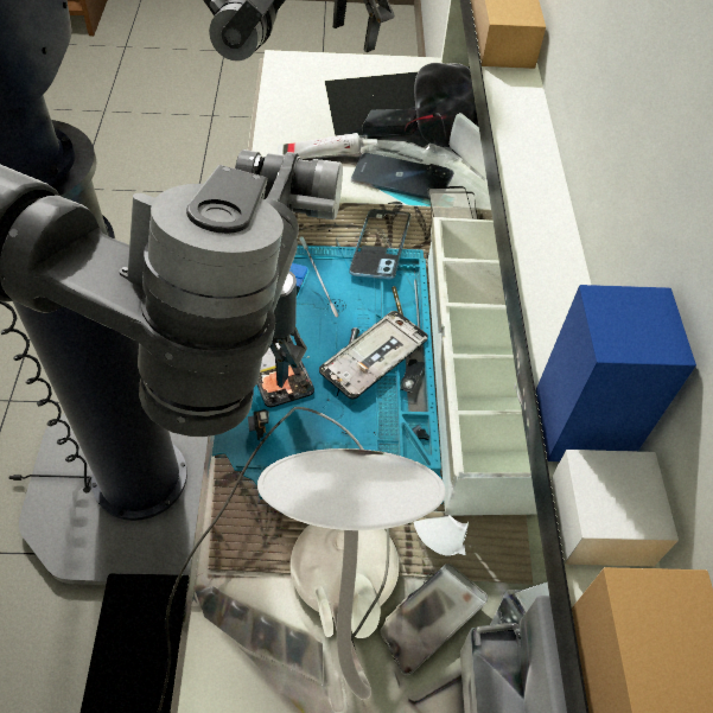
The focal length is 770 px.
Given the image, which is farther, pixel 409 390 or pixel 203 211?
pixel 409 390

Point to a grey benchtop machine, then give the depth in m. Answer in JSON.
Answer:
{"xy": [500, 654], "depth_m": 0.782}

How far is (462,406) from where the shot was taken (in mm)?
1066

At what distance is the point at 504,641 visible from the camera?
31.09 inches

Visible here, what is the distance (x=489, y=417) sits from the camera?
0.954 metres

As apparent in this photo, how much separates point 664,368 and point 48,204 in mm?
501

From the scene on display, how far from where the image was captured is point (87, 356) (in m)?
1.250

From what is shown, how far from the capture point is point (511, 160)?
107.9 cm

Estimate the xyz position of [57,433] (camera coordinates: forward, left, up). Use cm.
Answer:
(181.6, 71.1, -18.4)

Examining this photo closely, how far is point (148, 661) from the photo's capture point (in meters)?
1.117

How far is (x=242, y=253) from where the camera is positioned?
408mm

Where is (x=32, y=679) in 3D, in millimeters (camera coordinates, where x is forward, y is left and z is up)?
(1523, 649, -646)

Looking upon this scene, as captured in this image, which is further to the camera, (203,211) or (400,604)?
(400,604)

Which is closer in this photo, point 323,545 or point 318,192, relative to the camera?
point 318,192

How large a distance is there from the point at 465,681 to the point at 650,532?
0.923 ft

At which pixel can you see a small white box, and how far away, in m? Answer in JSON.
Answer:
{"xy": [615, 496], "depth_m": 0.699}

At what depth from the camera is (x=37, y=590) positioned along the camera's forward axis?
1.632 metres

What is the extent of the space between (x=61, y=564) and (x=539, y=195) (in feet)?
4.081

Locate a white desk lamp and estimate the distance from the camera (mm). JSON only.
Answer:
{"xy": [354, 552], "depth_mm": 736}

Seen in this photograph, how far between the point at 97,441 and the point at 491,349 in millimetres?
787
